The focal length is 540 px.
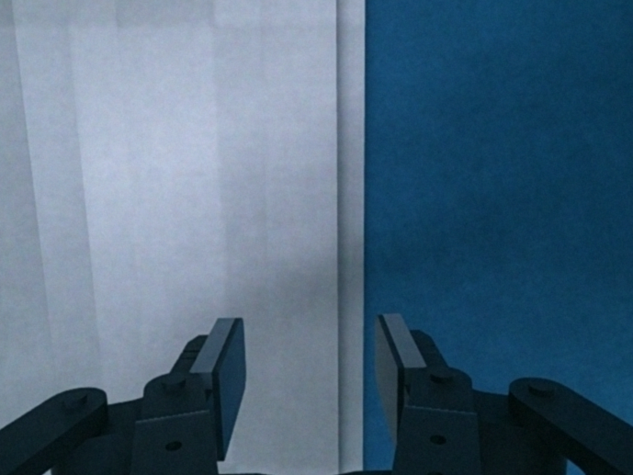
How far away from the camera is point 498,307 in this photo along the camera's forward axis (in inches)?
9.59

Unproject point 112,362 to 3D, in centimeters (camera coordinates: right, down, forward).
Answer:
(-9.4, 5.7, 24.7)

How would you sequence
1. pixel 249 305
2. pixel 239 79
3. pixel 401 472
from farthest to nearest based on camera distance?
pixel 249 305
pixel 239 79
pixel 401 472

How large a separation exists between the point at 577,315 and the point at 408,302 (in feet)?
0.251

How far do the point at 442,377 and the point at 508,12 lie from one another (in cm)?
16.9

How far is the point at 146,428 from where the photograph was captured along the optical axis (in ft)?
0.285

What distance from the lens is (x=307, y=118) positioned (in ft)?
0.726

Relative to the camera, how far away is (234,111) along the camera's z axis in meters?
0.223

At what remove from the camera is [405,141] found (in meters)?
0.228

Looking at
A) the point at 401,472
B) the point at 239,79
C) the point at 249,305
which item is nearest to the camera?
the point at 401,472

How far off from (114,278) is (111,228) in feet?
0.075

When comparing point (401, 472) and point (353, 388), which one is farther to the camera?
point (353, 388)

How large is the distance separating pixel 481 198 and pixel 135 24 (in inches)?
6.37

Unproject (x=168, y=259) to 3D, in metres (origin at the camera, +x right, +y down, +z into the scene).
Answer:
(-0.065, 0.010, 0.237)

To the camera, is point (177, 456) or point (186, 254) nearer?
point (177, 456)

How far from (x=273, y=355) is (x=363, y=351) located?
0.136 feet

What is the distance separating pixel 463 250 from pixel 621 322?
80 millimetres

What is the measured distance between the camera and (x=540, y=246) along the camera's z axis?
237 mm

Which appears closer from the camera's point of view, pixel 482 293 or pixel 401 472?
pixel 401 472

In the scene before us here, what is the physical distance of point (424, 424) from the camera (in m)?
0.087

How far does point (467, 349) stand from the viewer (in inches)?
9.77

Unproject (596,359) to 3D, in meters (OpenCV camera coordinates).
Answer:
(0.129, 0.056, 0.248)

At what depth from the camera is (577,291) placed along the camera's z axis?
0.792 feet
